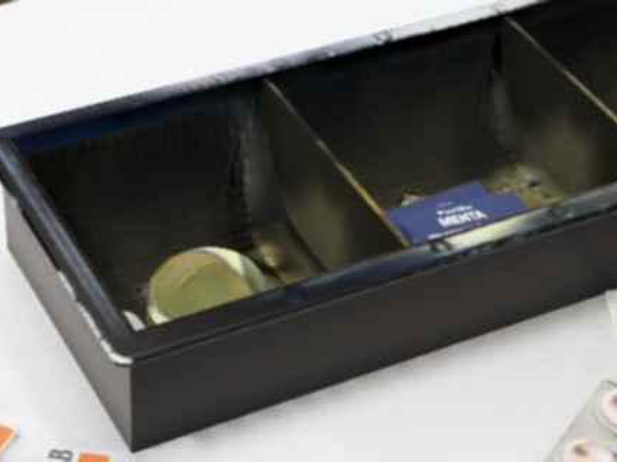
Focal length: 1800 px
Would you say pixel x=312, y=262 lies more than 80 centimetres from where the camera is? Reply YES or NO.
NO
Find the depth of pixel x=260, y=241. (Unit: centimetres) A rough figure will do. Number only.
43
Let me know the depth of pixel x=418, y=162. (Unit: centimetres) A rough figure will do. Number only.
45
What distance is pixel x=424, y=309 from the camera at? (Unit: centimetres) A rough figure will do. Number only.
40
How far back from the lens is pixel x=538, y=273? (Unit: centimetres) A rough figure will do. Number only.
41
What distance separates pixel x=240, y=218 from the camera? (Unit: centimetres) A rough figure will do. Number only.
43
Can you tell how far pixel x=607, y=391 is from the camera? (Unit: centimetres) A rough figure will do. Number only.
40
